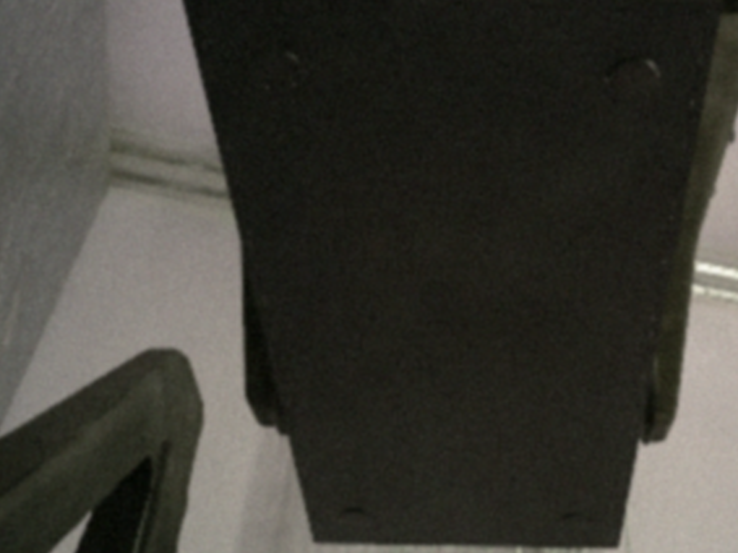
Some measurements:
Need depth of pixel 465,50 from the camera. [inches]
Its depth is about 5.2 in.
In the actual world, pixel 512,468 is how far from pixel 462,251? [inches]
Close to 2.5 in.
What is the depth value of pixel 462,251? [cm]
Somewhere near 16.0 cm.
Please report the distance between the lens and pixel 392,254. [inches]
6.4 in.
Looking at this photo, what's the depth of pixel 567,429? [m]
Estimated at 0.192 m.
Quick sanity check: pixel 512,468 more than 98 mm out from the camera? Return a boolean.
True
